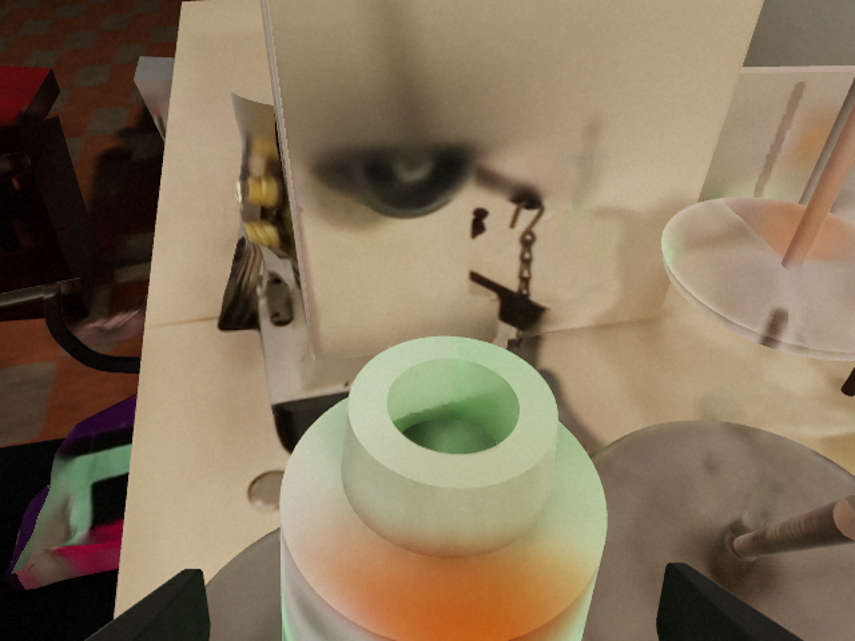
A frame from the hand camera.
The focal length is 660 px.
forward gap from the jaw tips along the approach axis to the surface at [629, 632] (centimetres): 5
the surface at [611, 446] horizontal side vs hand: right
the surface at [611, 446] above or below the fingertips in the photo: above
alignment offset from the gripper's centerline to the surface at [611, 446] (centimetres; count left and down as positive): (-6, 4)
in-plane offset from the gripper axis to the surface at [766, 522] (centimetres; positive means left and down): (-11, 5)
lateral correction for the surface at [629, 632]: right
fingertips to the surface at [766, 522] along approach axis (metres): 0.08
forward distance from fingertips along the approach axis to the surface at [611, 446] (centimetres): 11
